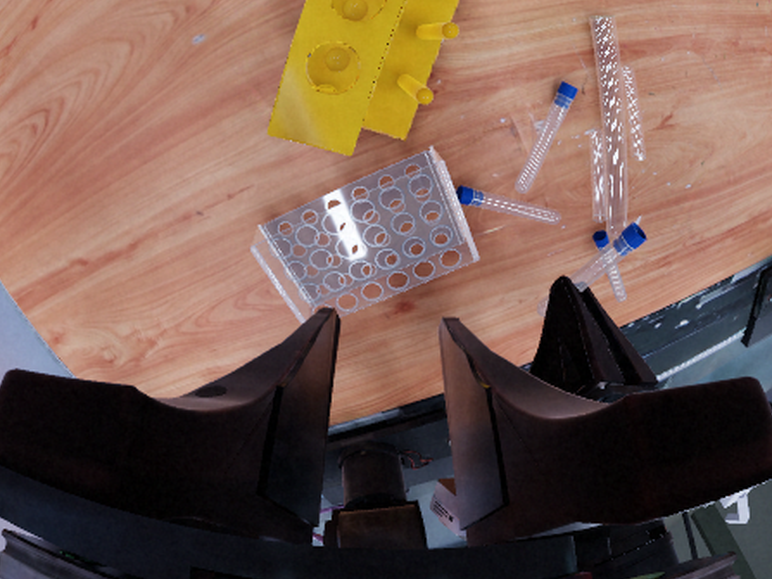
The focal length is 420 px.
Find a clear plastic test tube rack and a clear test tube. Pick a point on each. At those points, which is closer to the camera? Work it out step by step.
Clear plastic test tube rack: at (268, 251), depth: about 25.2 cm
Clear test tube: at (479, 201), depth: about 28.1 cm
Depths: 25.2 < 28.1
Answer: clear plastic test tube rack
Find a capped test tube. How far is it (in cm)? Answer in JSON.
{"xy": [608, 256], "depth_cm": 21.4}
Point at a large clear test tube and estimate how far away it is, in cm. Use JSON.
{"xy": [612, 137], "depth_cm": 26.5}
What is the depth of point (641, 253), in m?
0.35
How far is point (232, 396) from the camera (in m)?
0.07
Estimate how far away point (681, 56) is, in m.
0.25
